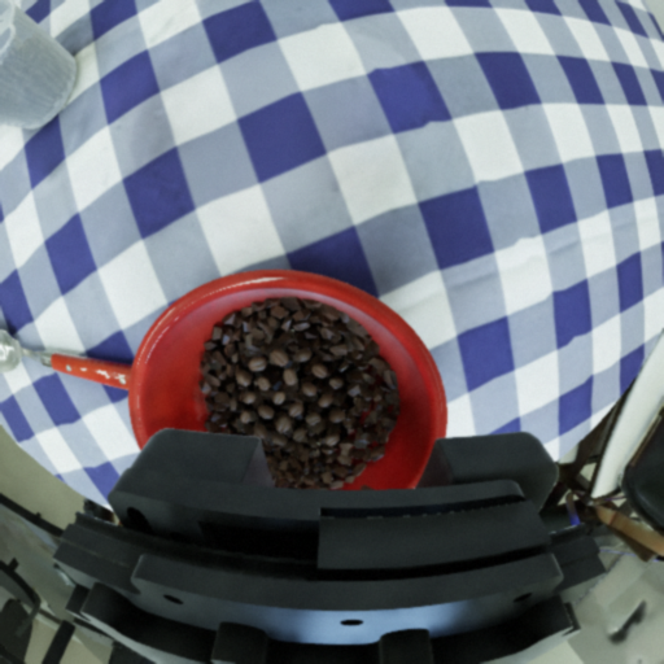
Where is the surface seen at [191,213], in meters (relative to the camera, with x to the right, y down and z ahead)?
(-0.082, -0.069, 0.170)

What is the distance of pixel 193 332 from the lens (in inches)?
6.40

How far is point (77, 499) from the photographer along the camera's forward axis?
1.142 m

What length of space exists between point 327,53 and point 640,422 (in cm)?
85.5

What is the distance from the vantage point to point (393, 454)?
184 millimetres

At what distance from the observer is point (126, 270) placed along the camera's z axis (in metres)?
0.176

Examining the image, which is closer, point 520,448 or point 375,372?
point 520,448

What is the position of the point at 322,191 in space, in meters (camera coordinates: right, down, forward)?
(-0.005, -0.078, 0.171)

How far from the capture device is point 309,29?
0.460ft

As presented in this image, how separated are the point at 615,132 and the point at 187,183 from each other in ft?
1.064

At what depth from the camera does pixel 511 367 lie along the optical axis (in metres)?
0.207

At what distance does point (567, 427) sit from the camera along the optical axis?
0.227 m

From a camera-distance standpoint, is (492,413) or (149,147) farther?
(492,413)

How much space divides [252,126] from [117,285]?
0.129m

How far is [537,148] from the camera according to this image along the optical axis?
0.166m

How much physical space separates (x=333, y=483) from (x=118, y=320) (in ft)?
0.580

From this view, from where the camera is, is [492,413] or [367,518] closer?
[367,518]
